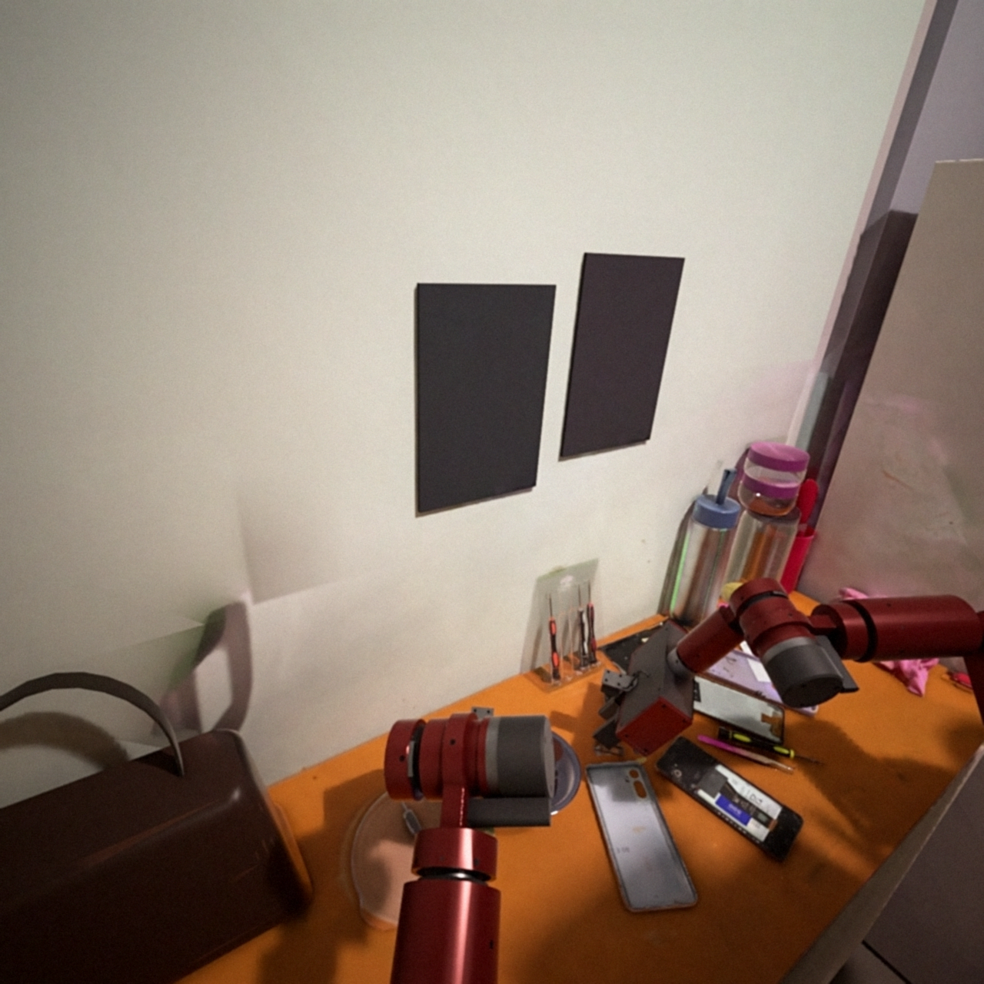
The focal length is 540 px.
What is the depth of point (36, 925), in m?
0.41
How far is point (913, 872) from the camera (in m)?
1.06
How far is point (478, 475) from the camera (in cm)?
64.6
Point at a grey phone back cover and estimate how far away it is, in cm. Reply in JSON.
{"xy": [655, 876], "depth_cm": 59.0}
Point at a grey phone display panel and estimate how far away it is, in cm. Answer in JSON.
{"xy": [768, 715], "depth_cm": 80.0}
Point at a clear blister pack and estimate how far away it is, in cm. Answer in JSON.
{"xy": [580, 629], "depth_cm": 84.4}
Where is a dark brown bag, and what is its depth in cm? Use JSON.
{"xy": [181, 837], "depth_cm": 46.5}
